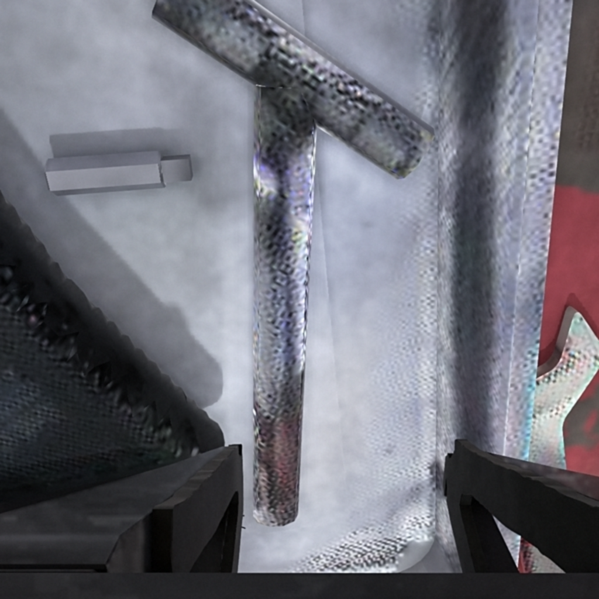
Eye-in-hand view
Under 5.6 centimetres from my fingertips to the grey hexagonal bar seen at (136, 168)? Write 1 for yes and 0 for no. 0
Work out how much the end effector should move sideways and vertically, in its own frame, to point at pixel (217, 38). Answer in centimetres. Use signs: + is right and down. -3.1, -9.9
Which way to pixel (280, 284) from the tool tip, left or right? left
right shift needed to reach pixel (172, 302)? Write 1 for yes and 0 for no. 0
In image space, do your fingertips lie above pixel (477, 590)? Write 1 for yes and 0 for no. 1
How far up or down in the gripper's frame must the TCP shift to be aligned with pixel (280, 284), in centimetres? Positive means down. -3.1
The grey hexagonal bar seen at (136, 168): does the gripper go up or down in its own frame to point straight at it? up
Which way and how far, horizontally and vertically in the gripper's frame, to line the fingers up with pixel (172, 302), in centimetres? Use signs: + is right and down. -5.3, -2.1
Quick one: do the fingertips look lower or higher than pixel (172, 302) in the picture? lower
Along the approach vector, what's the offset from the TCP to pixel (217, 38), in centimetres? 4.0
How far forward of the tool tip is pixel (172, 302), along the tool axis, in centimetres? 7.0
